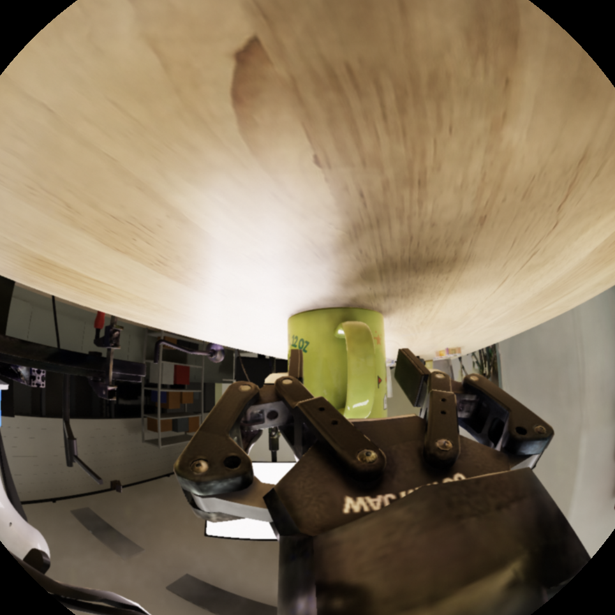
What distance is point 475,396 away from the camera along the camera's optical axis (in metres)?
0.108

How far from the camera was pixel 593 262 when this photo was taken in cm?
10.1

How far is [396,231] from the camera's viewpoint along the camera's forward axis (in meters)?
0.097

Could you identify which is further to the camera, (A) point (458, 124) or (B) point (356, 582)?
(A) point (458, 124)

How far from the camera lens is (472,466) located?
0.202 feet

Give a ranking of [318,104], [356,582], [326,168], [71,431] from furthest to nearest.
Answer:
[71,431] → [326,168] → [318,104] → [356,582]

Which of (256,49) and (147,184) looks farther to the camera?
(147,184)

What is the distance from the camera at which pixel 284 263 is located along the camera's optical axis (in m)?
0.125

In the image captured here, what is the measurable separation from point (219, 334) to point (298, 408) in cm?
23.8

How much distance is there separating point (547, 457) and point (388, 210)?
1.663 meters

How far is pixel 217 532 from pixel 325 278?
716 millimetres

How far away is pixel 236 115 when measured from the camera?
0.047 metres

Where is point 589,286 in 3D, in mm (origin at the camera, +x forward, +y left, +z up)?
(144, -264, 20)

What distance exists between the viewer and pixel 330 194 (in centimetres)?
7.7

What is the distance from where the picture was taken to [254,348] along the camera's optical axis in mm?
424

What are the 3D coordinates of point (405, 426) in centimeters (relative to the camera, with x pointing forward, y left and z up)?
(8.7, -3.7, -4.4)

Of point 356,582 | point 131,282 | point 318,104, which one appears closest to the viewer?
point 356,582

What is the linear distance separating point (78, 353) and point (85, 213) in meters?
0.393

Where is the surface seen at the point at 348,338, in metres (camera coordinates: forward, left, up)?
(0.153, -0.024, -0.018)

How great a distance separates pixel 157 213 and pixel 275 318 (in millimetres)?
160

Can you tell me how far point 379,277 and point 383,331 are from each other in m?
0.080

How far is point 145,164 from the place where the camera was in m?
0.057

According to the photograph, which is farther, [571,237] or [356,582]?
[571,237]
